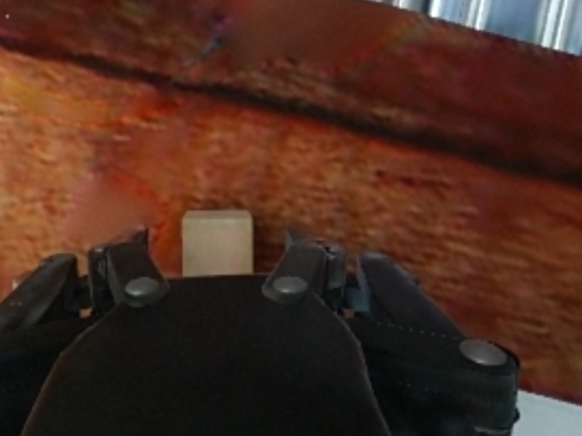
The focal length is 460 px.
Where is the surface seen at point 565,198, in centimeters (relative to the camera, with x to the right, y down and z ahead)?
(12.8, -1.4, 24.8)

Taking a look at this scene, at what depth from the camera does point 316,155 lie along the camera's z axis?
225 millimetres

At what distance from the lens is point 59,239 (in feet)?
0.687

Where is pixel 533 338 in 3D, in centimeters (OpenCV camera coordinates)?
(11.1, 5.3, 25.5)

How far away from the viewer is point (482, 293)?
0.813ft

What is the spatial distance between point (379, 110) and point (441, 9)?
0.193 ft

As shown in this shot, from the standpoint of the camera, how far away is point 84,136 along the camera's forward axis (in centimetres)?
20.4

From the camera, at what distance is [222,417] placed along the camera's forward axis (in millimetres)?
65

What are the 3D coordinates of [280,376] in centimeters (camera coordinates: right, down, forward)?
(-0.3, 2.3, 7.3)

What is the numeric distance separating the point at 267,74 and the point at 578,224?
0.550 feet

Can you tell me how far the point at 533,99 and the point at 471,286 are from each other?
96 millimetres

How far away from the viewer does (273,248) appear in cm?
22.8

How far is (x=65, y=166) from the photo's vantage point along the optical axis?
0.672 ft

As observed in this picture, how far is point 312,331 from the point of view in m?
0.089

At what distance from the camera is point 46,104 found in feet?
0.650

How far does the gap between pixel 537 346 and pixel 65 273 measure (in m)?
0.225
